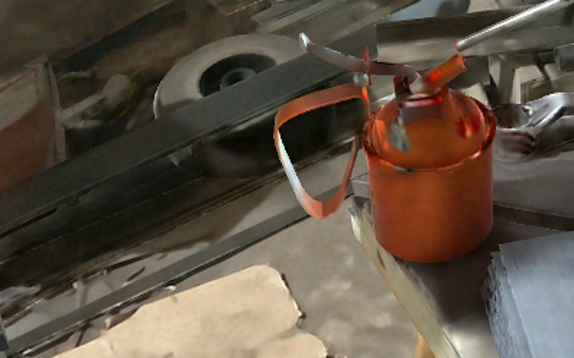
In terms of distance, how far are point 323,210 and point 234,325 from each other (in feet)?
3.460

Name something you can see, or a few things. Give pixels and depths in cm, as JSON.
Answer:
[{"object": "grey plate", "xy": [522, 342], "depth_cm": 57.4}, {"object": "orange oil can", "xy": [441, 197], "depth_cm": 63.0}, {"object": "large steel wrench", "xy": [540, 116], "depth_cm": 71.1}]

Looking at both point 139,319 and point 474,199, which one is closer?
point 474,199

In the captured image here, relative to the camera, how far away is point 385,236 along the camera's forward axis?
2.196 feet

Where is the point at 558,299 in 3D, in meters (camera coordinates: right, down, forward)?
(0.135, 0.060, 0.586)

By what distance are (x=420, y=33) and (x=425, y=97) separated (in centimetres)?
114.9

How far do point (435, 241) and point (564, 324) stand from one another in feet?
0.334

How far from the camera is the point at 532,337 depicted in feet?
1.872

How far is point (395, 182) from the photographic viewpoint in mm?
631

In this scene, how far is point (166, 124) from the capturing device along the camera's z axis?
187.8 cm

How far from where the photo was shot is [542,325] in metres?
0.575

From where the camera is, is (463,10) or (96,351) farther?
(463,10)

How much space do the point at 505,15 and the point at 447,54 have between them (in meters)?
0.105

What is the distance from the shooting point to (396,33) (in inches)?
68.59

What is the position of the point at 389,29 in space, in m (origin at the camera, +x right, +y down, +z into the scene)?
(0.151, -0.220, 1.736)

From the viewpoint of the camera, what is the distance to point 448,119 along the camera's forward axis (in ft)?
2.034

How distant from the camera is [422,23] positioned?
1.735m
